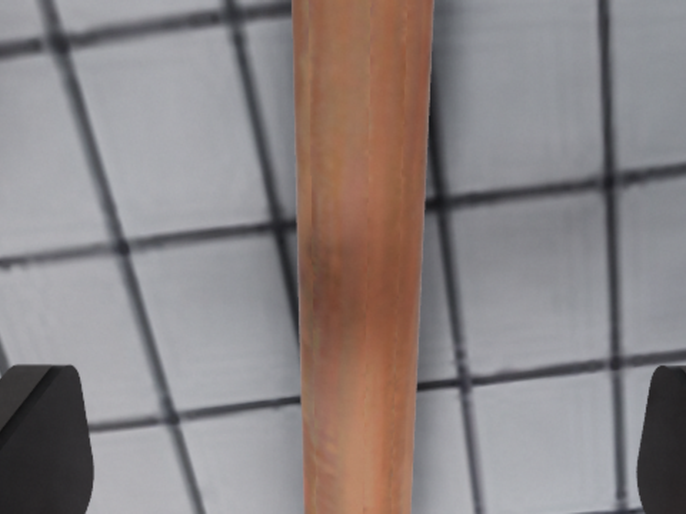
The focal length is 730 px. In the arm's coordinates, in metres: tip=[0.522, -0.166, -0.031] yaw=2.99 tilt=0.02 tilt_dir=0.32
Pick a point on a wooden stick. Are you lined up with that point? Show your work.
Wooden stick: pixel (349, 350)
Going straight down, the gripper lands at: (368, 270)
Error right in the picture ≈ -0.004 m
Error up in the picture ≈ -0.019 m
Picture right, in the arm's axes = (cos(yaw), sin(yaw)) = (cos(2.99), sin(2.99)) = (-0.989, 0.151)
Picture up, in the arm's axes = (-sin(yaw), cos(yaw)) = (-0.151, -0.989)
Move = error right * picture right + error up * picture up = -0.004 * (-0.989, 0.151) + (-0.019) * (-0.151, -0.989) = (0.007, 0.018) m
New position = tip + move = (0.522, -0.166) + (0.007, 0.018) = (0.529, -0.148) m
Length of the move = sqrt(0.007^2 + 0.018^2) = 0.019 m
Lined up (within 0.02 m)? 0.019 < 0.02, so yes
